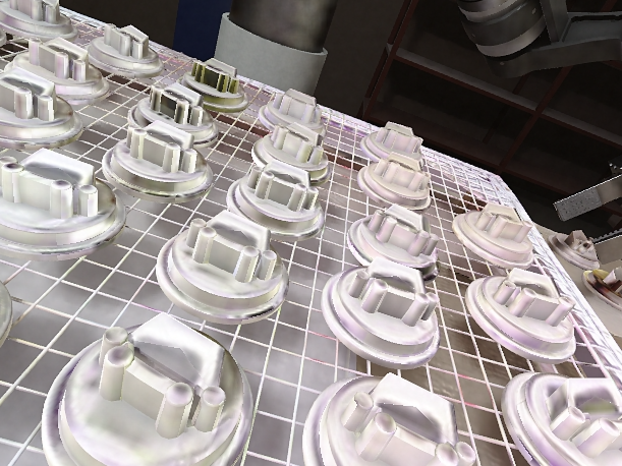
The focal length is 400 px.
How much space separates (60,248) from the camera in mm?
179

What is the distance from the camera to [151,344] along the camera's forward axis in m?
0.134

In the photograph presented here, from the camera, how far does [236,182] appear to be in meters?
0.273

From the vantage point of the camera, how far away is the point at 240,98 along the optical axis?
14.53 inches

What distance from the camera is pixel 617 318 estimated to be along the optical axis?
16.72 inches

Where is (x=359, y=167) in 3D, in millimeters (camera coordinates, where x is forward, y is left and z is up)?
(524, -64, 86)

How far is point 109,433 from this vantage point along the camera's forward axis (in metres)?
0.117

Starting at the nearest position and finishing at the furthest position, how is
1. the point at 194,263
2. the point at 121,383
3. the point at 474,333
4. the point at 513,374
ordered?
1. the point at 121,383
2. the point at 194,263
3. the point at 513,374
4. the point at 474,333

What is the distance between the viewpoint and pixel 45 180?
0.178 metres

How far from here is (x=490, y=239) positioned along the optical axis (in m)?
0.303

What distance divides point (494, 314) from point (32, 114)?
296 mm

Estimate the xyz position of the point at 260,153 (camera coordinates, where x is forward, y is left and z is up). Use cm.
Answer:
(31.5, 4.0, 6.3)

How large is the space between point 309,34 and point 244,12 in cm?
10.0

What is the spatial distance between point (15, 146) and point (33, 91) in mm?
39

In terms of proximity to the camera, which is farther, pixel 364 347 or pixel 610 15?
pixel 610 15

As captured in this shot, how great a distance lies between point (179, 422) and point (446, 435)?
9.2 cm

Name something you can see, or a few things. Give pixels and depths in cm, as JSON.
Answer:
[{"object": "white wire tray", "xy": [495, 188], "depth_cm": 42.7}]

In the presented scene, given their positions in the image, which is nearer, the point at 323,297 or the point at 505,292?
the point at 323,297
